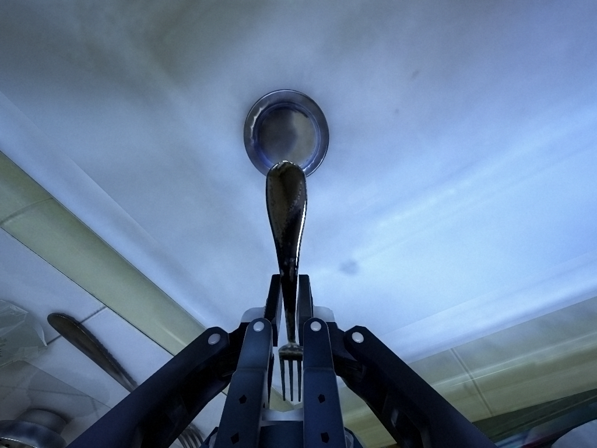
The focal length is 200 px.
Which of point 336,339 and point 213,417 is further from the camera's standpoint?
point 213,417

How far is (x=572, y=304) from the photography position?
0.17 metres

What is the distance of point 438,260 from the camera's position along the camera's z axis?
0.23 meters

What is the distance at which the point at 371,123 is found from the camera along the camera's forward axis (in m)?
0.26

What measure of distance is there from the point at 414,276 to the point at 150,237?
0.27 m

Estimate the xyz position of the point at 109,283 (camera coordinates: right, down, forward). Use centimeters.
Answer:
(-13.2, 4.2, 14.0)

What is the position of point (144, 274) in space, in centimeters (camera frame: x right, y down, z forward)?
(-12.1, 3.9, 15.7)

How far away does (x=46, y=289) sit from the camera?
0.450 ft

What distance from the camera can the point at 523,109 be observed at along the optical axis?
0.806 feet

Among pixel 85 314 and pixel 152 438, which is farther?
pixel 85 314

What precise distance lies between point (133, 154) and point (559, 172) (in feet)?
1.45

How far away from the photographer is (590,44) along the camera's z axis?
0.722ft

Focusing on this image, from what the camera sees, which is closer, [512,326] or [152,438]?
[152,438]

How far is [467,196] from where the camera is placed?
0.26 m

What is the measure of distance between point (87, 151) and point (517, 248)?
389 millimetres

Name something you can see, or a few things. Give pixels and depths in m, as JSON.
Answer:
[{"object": "metal utensil", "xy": [80, 340], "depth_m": 0.152}]

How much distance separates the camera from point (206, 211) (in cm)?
23.5

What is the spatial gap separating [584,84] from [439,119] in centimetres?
16.1
